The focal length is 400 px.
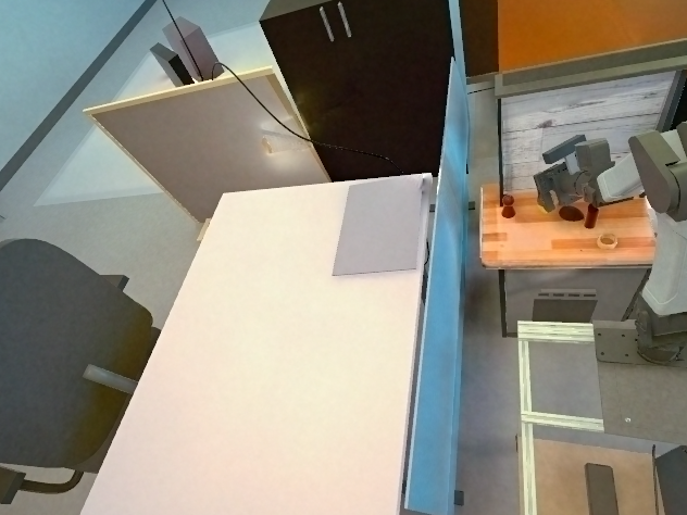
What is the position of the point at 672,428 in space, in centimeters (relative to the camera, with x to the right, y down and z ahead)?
(57.6, 29.9, 69.4)

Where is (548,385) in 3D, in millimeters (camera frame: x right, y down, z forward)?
(693, 432, 1342)

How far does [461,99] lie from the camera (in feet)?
4.48

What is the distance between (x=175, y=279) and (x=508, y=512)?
1896 mm

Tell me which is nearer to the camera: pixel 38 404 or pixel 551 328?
pixel 551 328

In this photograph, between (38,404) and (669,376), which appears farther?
(38,404)

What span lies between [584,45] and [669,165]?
0.81 m

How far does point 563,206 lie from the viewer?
104.2 centimetres

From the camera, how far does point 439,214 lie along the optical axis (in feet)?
3.28

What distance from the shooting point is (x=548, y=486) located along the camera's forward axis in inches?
41.65

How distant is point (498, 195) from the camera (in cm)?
117.4

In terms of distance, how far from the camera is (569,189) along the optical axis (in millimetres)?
904

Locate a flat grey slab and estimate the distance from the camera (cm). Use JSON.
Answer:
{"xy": [363, 241], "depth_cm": 101.5}

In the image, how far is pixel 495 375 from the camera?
1414mm

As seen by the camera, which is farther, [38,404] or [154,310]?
[154,310]

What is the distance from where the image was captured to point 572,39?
1.18 meters

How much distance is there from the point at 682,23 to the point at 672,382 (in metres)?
0.97

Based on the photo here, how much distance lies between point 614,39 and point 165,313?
2.18 metres
